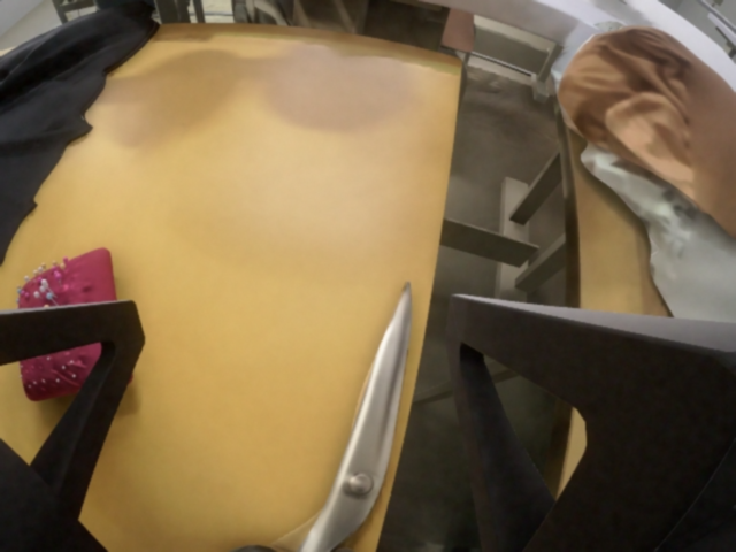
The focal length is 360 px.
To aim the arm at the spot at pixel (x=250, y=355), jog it 4 cm left and 7 cm down.
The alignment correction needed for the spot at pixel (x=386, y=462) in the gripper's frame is 3 cm right and 11 cm down.
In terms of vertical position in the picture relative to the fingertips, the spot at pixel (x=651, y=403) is further down.
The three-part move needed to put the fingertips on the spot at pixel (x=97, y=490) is 14 cm left, 13 cm down and 1 cm forward.
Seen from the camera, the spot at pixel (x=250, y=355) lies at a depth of 19 cm.
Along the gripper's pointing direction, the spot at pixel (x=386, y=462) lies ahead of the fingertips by 4 cm.
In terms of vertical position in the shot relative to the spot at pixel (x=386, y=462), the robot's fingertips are further up.
